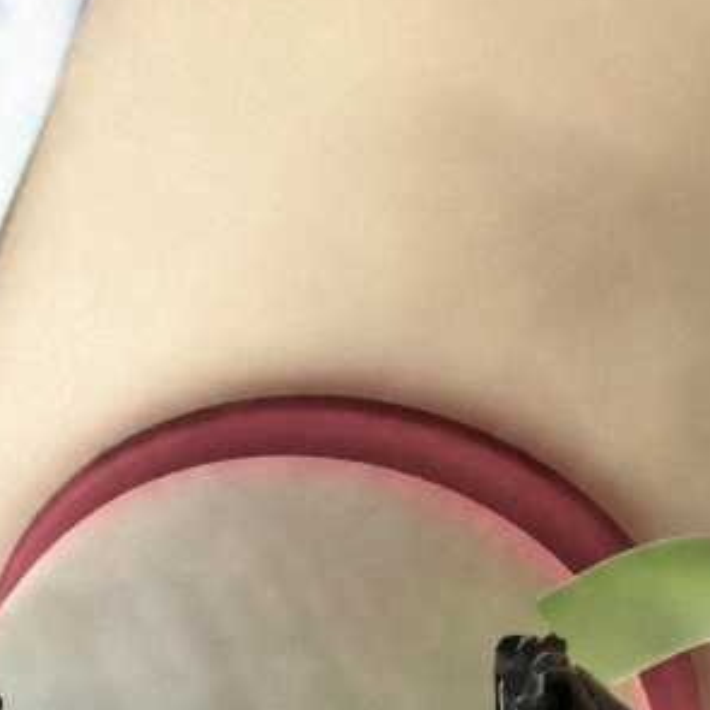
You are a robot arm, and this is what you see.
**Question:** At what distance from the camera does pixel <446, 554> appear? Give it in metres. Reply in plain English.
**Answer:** In camera coordinates, pixel <446, 554> has a depth of 0.191 meters.

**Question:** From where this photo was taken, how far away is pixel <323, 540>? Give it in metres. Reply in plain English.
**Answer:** Pixel <323, 540> sits 0.188 meters from the camera.

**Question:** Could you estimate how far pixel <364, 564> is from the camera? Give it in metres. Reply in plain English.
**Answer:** Seen from the camera, pixel <364, 564> lies at a depth of 0.185 meters.

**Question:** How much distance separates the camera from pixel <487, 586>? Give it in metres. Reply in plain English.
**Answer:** Pixel <487, 586> has a depth from the camera of 0.190 meters.

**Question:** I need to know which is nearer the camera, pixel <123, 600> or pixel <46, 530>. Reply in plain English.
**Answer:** Between pixel <123, 600> and pixel <46, 530>, the one that comes first in depth is pixel <123, 600>.

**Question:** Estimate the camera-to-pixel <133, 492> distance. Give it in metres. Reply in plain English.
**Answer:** The estimated depth of pixel <133, 492> from the camera is 0.209 meters.

